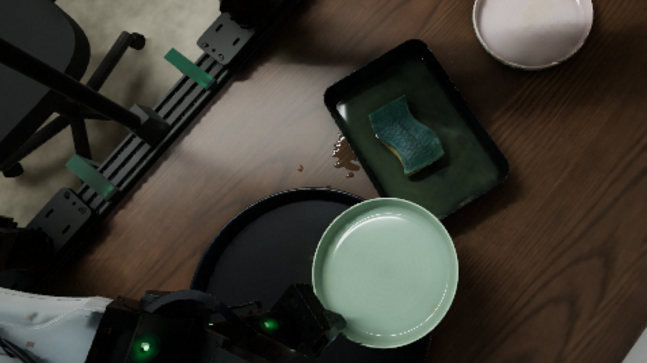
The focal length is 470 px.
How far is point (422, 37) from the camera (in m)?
0.79
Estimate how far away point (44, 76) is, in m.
0.56
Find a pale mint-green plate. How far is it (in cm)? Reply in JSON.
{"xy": [398, 290], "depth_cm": 59.8}
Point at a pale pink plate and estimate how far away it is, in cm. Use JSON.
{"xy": [507, 18], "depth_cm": 77.7}
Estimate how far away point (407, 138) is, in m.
0.72
